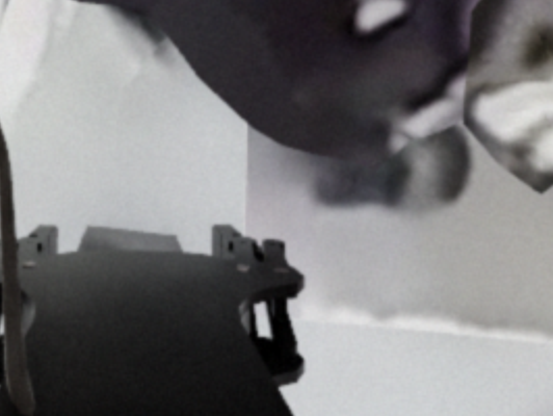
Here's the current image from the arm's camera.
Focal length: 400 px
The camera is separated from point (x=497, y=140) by 183 millimeters.
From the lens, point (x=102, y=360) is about 67 millimeters away.
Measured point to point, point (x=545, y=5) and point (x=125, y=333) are 157 millimeters apart.
